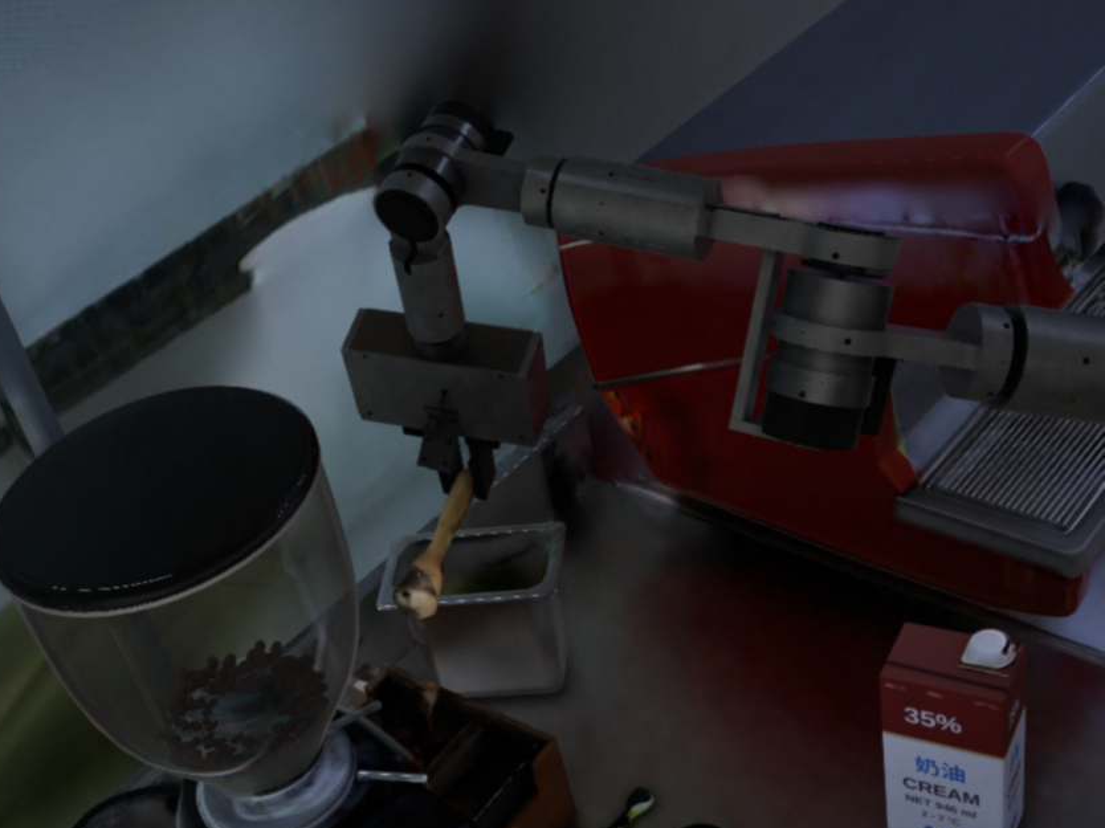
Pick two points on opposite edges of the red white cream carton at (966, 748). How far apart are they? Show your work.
Real size: about 10.9 cm
Opposite edges: (883, 747), (1023, 750)
Apparent size = sqrt((1023 - 883)^2 + (750 - 747)^2) = 140 px
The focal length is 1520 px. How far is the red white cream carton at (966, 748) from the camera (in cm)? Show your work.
Depth = focal length * real size / apparent size = 1520 * 10.9 / 140 = 118.3 cm
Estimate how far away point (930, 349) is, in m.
0.906
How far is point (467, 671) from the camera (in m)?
1.505
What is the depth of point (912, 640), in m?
1.189
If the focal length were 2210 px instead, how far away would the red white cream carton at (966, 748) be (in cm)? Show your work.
Depth = focal length * real size / apparent size = 2210 * 10.9 / 140 = 172.1 cm
